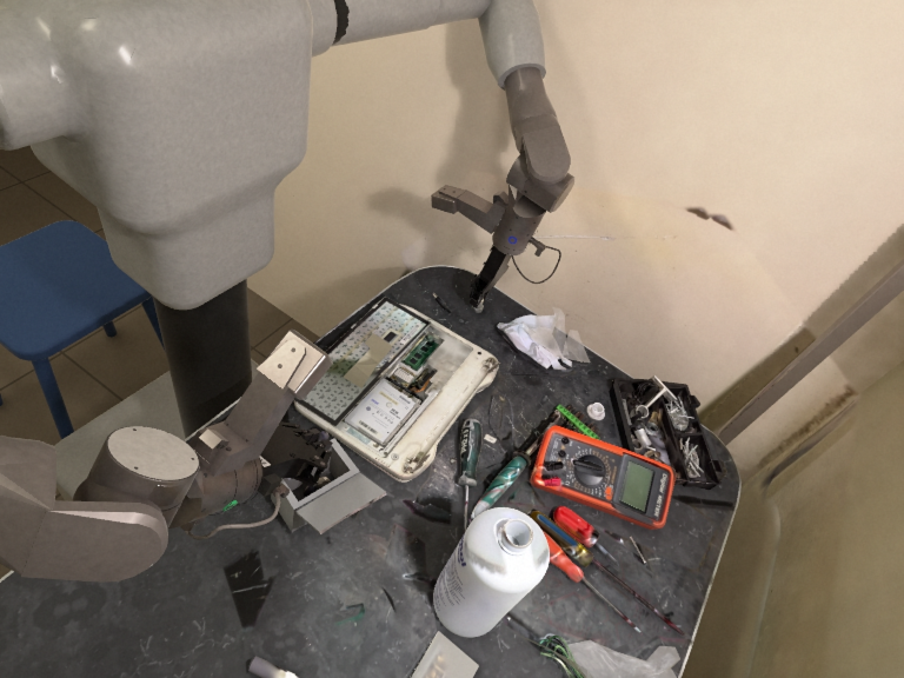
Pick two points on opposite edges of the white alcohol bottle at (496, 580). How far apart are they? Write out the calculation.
True size: about 8.4 cm
Edges: (459, 543), (518, 602)
Apparent size = sqrt((518 - 459)^2 + (602 - 543)^2) = 83 px
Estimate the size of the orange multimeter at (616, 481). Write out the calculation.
True size: about 19.9 cm
Edges: (538, 452), (669, 501)
Apparent size = sqrt((669 - 538)^2 + (501 - 452)^2) = 140 px
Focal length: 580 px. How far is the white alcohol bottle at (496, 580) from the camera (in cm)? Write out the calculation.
Distance from the camera = focal length * true size / apparent size = 580 * 8.4 / 83 = 58.7 cm
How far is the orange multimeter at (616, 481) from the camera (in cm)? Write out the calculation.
Distance from the camera = focal length * true size / apparent size = 580 * 19.9 / 140 = 82.4 cm
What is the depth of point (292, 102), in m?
0.64
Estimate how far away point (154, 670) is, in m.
0.60
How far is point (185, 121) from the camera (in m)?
0.54
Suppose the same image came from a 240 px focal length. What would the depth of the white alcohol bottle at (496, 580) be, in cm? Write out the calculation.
Distance from the camera = focal length * true size / apparent size = 240 * 8.4 / 83 = 24.3 cm
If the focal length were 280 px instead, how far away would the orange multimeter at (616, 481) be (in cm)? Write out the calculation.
Distance from the camera = focal length * true size / apparent size = 280 * 19.9 / 140 = 39.8 cm
